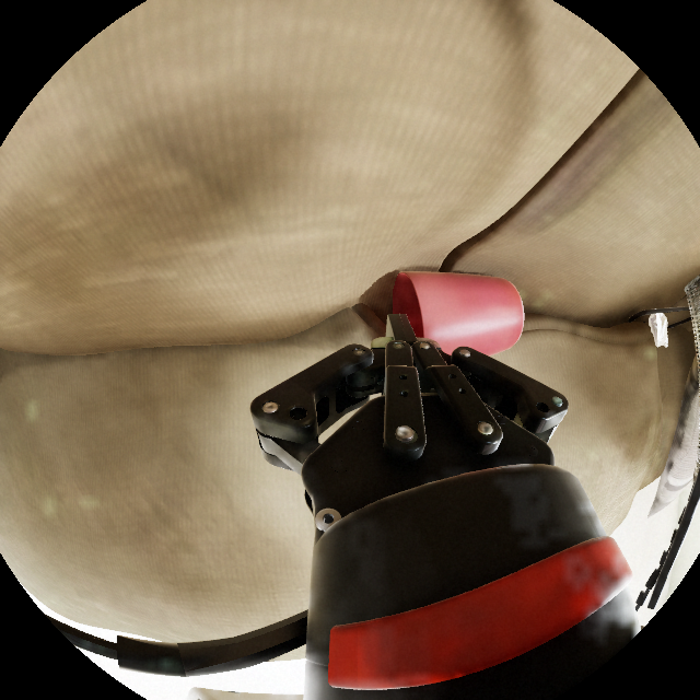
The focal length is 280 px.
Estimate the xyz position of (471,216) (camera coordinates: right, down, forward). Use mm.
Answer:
(55, -60, 107)

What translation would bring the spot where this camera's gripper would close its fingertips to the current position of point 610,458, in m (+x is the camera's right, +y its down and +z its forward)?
(0.245, 0.128, 0.015)

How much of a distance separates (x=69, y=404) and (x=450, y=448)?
277 mm

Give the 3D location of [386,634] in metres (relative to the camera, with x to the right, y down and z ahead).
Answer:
(0.005, 0.038, 0.023)

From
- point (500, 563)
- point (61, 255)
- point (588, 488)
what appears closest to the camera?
point (500, 563)

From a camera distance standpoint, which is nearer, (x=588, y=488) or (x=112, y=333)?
(x=112, y=333)

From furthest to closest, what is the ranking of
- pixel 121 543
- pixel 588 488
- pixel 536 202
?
1. pixel 588 488
2. pixel 121 543
3. pixel 536 202

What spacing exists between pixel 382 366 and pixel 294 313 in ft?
0.209

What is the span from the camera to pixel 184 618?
0.126 meters

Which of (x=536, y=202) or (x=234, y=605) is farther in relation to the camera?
(x=234, y=605)

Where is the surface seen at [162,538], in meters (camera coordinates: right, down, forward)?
(-0.128, 0.129, 0.129)

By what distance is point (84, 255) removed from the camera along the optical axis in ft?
0.243

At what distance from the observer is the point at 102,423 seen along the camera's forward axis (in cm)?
14.9

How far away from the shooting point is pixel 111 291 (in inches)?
3.98

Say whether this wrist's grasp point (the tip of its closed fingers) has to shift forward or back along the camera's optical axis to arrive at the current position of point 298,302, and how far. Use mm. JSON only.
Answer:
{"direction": "back", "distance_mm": 24}

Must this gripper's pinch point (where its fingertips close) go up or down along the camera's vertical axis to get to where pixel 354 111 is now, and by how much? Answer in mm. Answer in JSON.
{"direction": "up", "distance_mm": 45}

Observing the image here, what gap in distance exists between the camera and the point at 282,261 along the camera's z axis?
0.109 m

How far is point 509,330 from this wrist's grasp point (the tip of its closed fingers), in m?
0.088

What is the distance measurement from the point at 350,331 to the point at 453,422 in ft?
0.383

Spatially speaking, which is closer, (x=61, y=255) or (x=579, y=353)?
(x=61, y=255)

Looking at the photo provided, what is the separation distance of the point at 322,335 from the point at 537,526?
6.51 inches

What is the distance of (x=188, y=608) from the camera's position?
0.415 feet

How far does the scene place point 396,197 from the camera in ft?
0.278

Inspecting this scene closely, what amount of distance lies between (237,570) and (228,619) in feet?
0.239

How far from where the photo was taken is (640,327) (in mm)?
192

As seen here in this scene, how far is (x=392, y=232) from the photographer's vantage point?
0.353 ft

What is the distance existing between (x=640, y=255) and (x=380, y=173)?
20.3 centimetres
